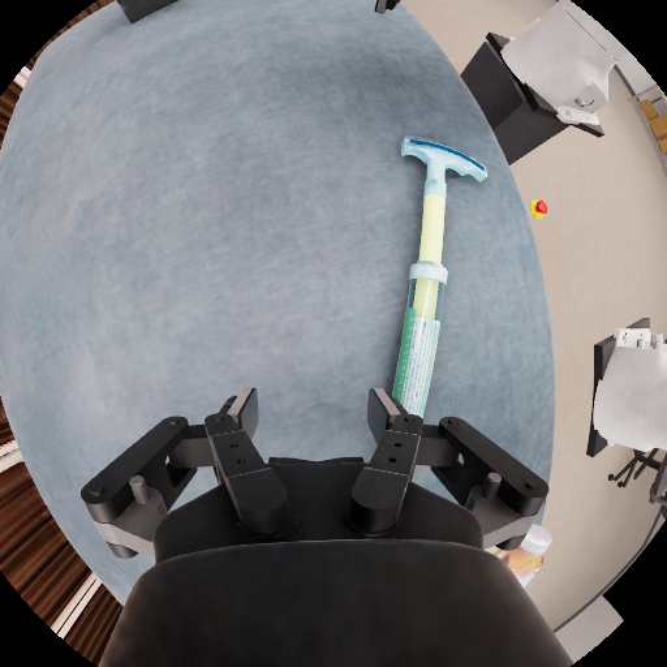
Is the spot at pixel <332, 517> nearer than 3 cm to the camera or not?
No.
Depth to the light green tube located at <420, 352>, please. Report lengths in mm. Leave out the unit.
201
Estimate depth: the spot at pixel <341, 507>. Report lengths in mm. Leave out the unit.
62
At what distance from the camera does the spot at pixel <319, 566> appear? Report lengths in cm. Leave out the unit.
2.2
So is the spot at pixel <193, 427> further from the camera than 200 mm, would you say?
No.
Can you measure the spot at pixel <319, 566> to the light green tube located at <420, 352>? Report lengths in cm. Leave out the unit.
19.0
